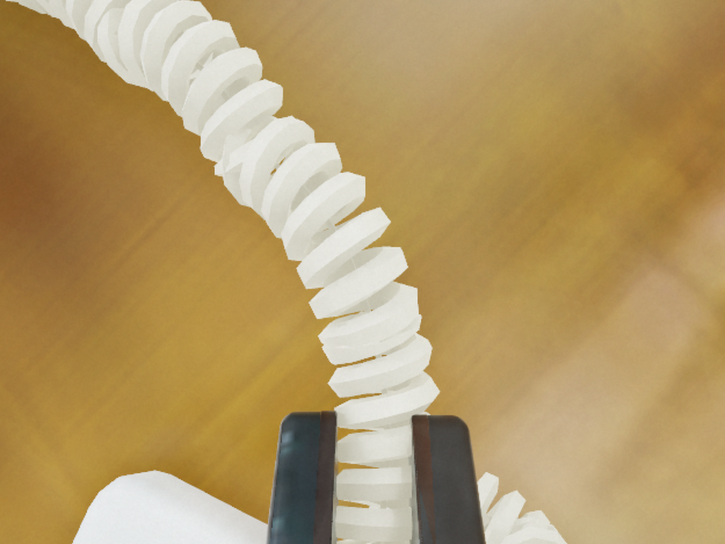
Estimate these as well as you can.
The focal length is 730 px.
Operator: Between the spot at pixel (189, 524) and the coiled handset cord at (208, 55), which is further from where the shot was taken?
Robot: The spot at pixel (189, 524).
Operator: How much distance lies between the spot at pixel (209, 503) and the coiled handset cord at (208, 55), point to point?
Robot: 3.1 inches.
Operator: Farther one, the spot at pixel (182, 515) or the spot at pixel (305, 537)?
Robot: The spot at pixel (182, 515).
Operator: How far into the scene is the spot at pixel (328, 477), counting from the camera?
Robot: 3.1 inches.
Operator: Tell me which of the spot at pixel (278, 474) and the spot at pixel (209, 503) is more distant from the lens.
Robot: The spot at pixel (209, 503).
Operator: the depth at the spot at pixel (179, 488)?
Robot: 5.2 inches.
